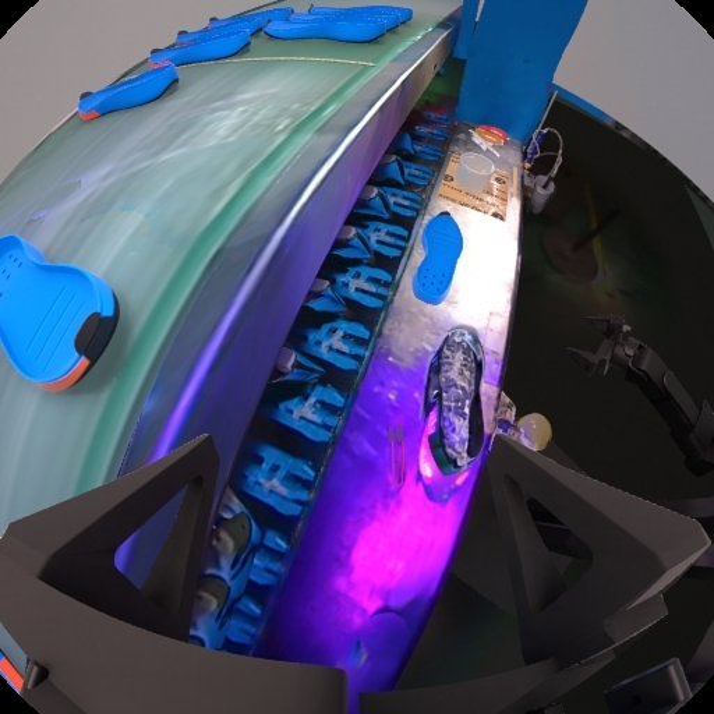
Q: quick check: the point at (131, 173) or the blue shoe sole @ (64, 311) closer to cam?
A: The blue shoe sole @ (64, 311) sits closer.
Q: Has the point at (551, 477) got more than 0.029 m of space between it and the camera? (yes/no)
A: Yes
Q: Compare the point at (74, 400) with the point at (656, 396): which one is closer to the camera?
A: The point at (74, 400) is closer to the camera.
Q: Range to the point at (488, 547) in m?
A: That's 0.937 m.
